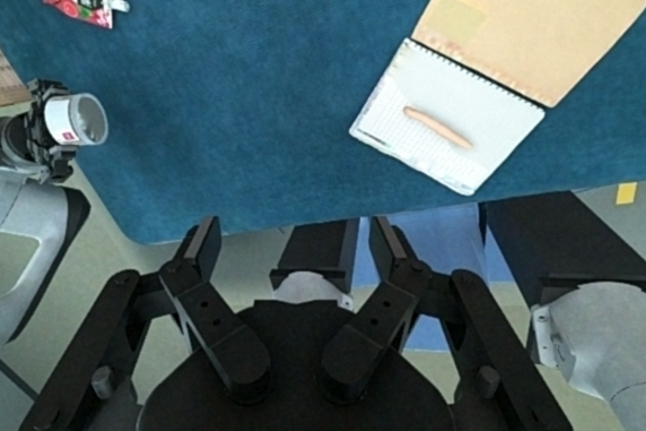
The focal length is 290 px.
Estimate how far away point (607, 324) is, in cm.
42.1
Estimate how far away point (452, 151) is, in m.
0.434
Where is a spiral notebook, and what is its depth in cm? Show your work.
Position in the image: (504, 25)
Edge pixels: (425, 10), (565, 94)
Apparent size = sqrt((565 - 425)^2 + (94 - 10)^2) = 163 px
True size ≈ 20.7 cm
Distance = focal length * true size / apparent size = 290 * 20.7 / 163 = 36.8 cm
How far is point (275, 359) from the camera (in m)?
0.088
